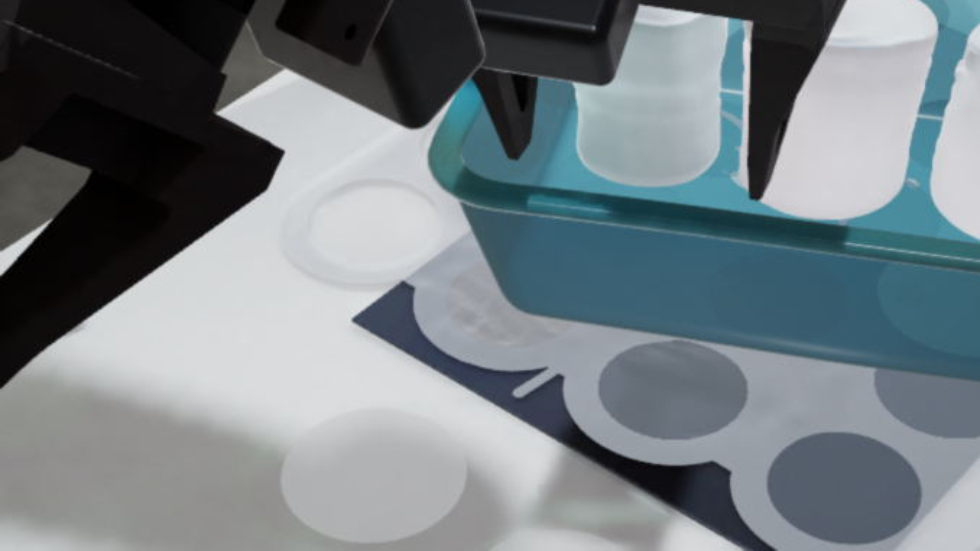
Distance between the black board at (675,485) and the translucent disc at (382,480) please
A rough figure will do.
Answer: 4 in.
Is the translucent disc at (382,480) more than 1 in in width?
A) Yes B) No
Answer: A
